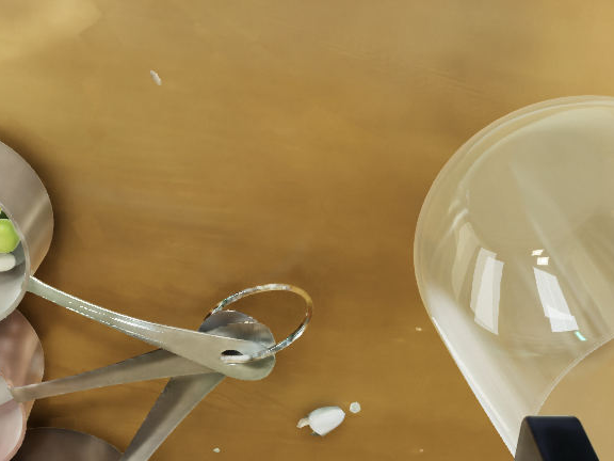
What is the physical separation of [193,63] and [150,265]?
76mm

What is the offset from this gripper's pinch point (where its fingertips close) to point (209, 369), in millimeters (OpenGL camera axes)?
(-17, -19, -130)

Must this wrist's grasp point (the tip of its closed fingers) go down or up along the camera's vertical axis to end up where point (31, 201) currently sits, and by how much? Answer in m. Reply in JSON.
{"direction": "up", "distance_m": 0.035}

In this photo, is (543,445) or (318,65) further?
(318,65)

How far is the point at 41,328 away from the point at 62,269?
2.9cm

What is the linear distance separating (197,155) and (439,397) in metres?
0.142

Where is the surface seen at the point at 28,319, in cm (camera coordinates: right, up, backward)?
(-10.2, -3.3, -27.8)

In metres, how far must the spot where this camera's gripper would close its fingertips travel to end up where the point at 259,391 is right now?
0.189

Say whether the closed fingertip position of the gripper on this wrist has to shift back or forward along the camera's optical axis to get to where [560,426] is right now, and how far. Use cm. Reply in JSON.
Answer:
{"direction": "back", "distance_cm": 1.8}

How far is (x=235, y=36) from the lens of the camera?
8.96 inches

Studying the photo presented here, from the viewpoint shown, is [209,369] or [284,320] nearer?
[209,369]

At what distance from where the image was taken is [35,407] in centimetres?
30.1

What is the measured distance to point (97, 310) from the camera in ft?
0.764

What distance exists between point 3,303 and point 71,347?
0.046m

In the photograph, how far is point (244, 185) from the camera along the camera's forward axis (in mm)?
254

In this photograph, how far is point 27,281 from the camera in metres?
0.230

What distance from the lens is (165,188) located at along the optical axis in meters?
0.253

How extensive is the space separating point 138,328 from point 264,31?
9.8 centimetres

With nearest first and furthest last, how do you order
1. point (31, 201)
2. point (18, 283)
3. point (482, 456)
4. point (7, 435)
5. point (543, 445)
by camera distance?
point (543, 445), point (31, 201), point (18, 283), point (7, 435), point (482, 456)

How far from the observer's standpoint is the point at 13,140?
9.47 inches

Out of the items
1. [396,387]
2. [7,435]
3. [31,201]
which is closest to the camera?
[31,201]

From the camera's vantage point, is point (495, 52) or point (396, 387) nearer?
point (495, 52)

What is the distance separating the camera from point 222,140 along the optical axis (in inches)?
9.65

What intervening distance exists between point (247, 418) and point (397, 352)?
2.64 inches

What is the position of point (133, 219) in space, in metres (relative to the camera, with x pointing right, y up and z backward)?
(-0.059, 0.004, -0.258)

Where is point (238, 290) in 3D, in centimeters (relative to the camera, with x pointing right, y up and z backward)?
(-2.5, -2.2, -27.7)

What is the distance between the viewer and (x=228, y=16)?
8.83 inches
